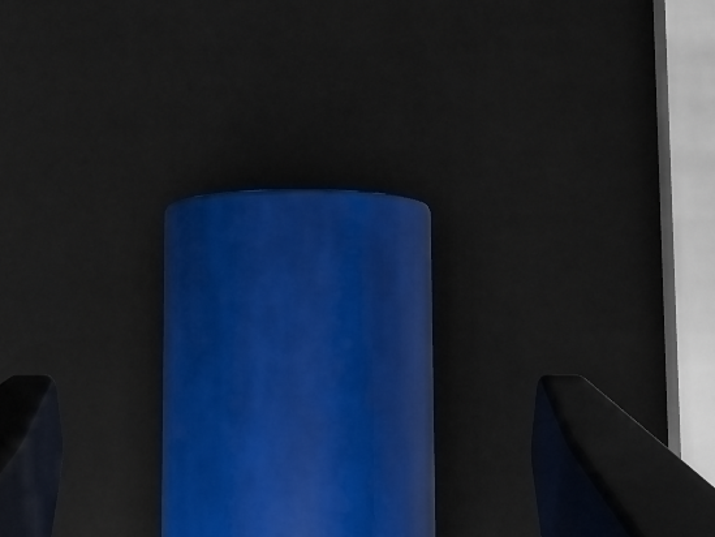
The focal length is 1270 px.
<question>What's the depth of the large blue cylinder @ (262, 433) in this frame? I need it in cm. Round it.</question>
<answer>approx. 14 cm</answer>
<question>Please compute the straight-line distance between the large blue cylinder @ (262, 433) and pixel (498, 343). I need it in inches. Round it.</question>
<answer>approx. 2 in</answer>
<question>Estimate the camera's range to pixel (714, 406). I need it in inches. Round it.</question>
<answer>approx. 7 in</answer>
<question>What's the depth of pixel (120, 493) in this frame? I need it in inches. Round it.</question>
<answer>approx. 7 in</answer>
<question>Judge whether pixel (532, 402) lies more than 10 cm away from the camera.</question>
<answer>yes</answer>
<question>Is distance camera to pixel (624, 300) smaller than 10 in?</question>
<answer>yes</answer>
